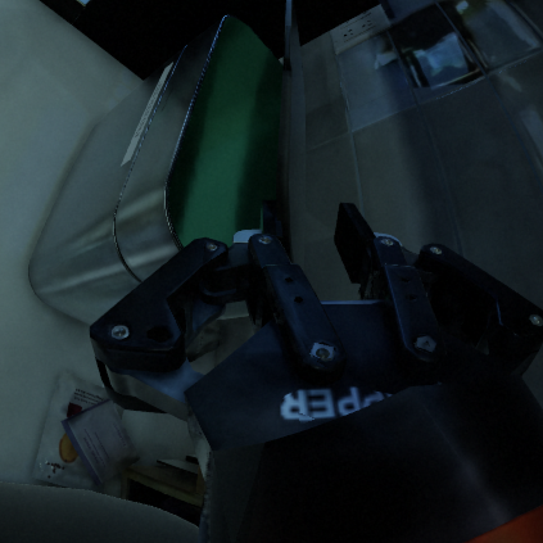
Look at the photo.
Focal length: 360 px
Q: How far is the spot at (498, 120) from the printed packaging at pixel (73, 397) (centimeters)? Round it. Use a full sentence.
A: The 3D distance between the spot at (498, 120) and the printed packaging at pixel (73, 397) comes to 53 cm.
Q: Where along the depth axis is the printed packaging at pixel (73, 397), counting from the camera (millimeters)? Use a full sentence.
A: Looking through the camera, the printed packaging at pixel (73, 397) is about 292 mm away.
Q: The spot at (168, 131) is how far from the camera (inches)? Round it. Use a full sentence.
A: The spot at (168, 131) appears at a camera distance of 7 in.
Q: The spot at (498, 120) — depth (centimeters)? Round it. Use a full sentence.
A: The spot at (498, 120) appears at a camera distance of 34 cm.
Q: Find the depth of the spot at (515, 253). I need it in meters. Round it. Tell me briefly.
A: The spot at (515, 253) is at a depth of 0.30 m.
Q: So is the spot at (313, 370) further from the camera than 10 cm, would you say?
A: No
